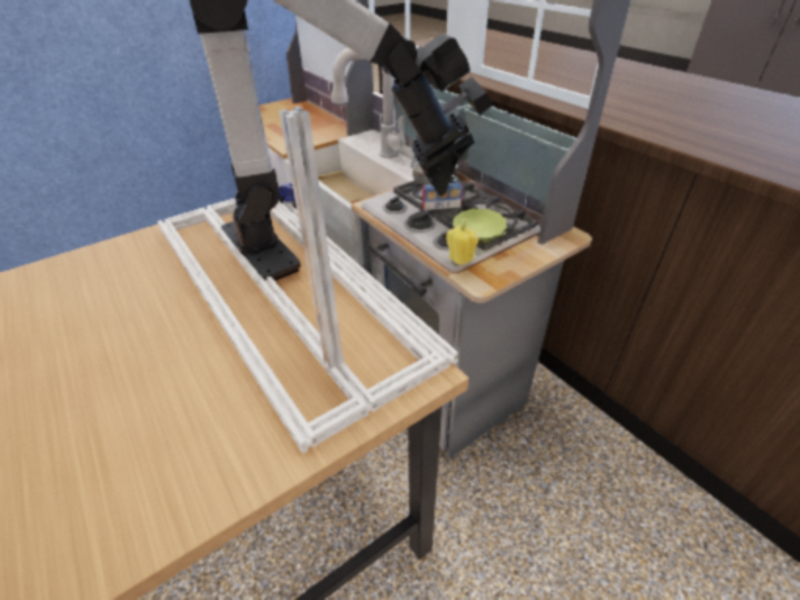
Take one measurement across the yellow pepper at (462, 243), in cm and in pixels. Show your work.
Physical size ≈ 6.1 cm
Edges: (451, 229), (473, 258)
Size in the image = √((473 − 451)² + (258 − 229)²) = 36 px
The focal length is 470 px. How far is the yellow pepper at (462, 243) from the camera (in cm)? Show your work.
Depth = focal length × physical size / size in the image = 470 × 6.1 / 36 = 79.6 cm
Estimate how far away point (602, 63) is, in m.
0.685
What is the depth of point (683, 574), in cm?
91.2
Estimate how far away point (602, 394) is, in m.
1.181
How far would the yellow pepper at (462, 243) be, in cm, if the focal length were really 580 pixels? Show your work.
Depth = focal length × physical size / size in the image = 580 × 6.1 / 36 = 98.3 cm
